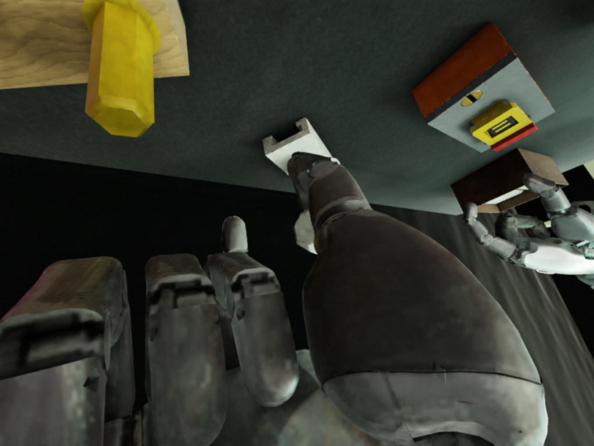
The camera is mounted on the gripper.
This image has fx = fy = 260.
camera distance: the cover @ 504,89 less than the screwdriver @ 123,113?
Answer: no
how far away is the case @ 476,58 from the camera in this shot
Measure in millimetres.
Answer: Its depth is about 215mm.
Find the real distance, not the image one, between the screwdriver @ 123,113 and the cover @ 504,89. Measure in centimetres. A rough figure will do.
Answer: roughly 29cm
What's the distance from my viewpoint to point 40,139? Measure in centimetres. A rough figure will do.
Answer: Somewhere near 22cm.
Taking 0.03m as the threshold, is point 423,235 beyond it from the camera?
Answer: yes
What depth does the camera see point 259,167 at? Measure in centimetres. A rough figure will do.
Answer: Approximately 33cm.
